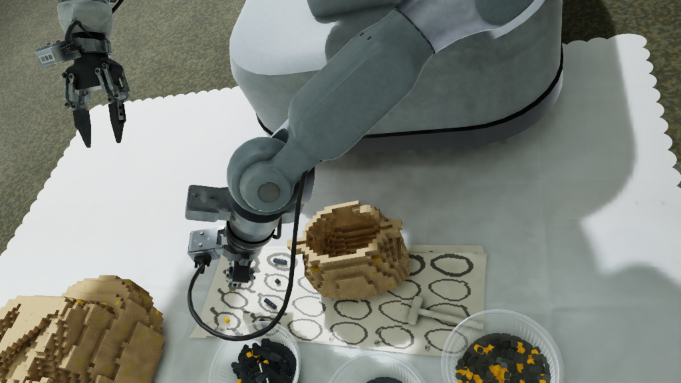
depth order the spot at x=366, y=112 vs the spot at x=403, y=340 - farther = the spot at x=403, y=340
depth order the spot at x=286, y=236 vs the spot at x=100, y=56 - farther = the spot at x=286, y=236
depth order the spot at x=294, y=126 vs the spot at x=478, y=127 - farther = the spot at x=478, y=127
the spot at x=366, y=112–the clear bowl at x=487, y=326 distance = 13.7 inches
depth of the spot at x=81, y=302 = 29.3 inches
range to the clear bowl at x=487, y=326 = 26.9 inches
